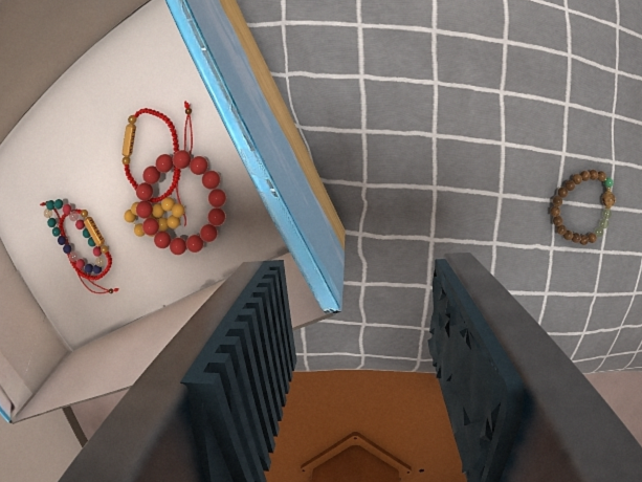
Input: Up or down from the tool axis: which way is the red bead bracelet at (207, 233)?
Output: down
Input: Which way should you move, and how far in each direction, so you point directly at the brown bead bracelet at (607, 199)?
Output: right 193 mm / up 5 mm
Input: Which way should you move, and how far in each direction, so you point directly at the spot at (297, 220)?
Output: left 25 mm / up 2 mm
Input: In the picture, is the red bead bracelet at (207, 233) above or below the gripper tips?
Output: above
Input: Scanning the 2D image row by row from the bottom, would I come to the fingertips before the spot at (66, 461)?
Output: no
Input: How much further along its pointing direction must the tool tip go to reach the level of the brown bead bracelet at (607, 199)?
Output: 174 mm
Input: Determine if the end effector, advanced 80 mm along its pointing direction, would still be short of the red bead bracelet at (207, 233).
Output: yes
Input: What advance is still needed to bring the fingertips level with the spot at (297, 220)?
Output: 77 mm
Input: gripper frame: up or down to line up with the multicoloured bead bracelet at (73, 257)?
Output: down
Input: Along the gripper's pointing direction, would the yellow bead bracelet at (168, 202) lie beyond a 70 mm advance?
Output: yes
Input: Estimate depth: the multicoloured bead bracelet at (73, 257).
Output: 260 mm
